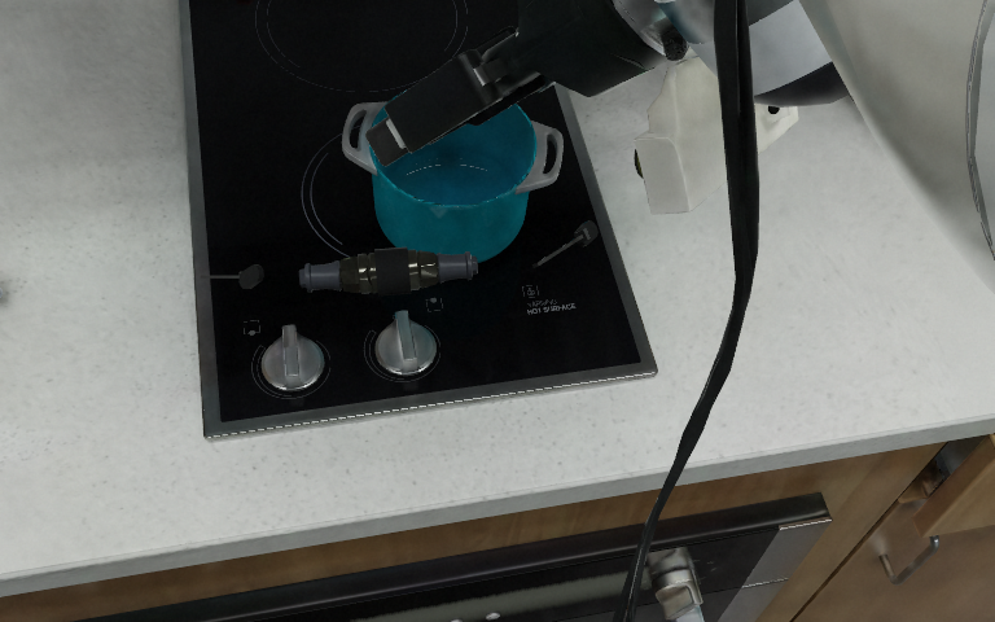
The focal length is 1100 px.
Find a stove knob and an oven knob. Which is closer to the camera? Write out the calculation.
Stove knob: at (408, 346), depth ≈ 71.7 cm
Oven knob: at (665, 586), depth ≈ 86.1 cm
Compare the depths: 71.7 < 86.1
Answer: stove knob
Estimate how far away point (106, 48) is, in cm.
88.4
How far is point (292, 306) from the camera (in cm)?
75.3
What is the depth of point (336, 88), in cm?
86.8
